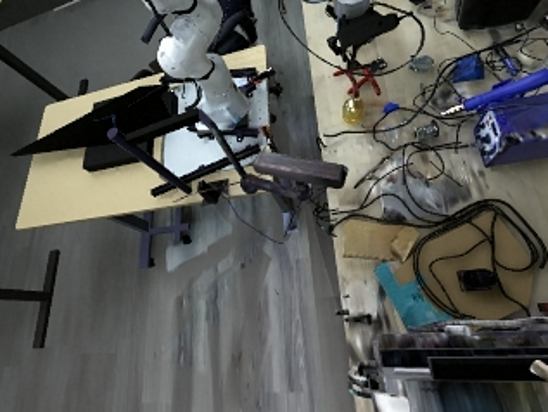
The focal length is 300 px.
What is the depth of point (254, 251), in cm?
187.4
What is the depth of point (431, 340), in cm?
55.2
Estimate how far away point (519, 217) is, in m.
0.765
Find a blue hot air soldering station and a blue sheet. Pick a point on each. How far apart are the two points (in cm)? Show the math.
Blue hot air soldering station: pixel (533, 127), depth ≈ 70.3 cm
Blue sheet: pixel (408, 305), depth ≈ 77.3 cm
Difference across the image ≈ 50.3 cm
Depth difference = 77.3 - 70.3 = 7.0 cm
Straight-line distance = √(difference across the image² + depth difference²) = √(50.3² + 7.0²) = 50.8 cm
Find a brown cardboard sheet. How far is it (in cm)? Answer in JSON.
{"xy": [465, 239], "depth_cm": 78.2}
